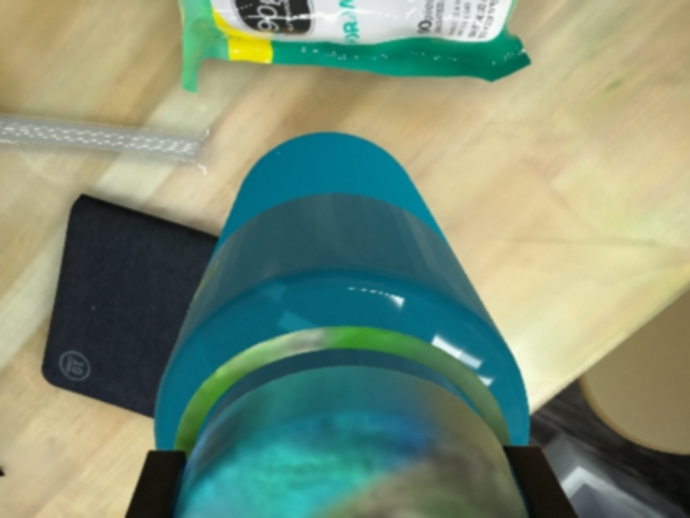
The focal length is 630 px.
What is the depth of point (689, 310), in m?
0.717
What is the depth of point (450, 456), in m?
0.107
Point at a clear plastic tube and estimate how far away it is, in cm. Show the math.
Pixel: (84, 147)
Opposite edges: (24, 155), (28, 116)
Span in pixels = √((28 - 24)² + (155 - 116)²) = 39 px
Actual span ≈ 2.1 cm
Depth = focal length · actual span / span in pixels = 630 · 2.1 / 39 = 33.9 cm
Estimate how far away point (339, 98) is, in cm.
32.9
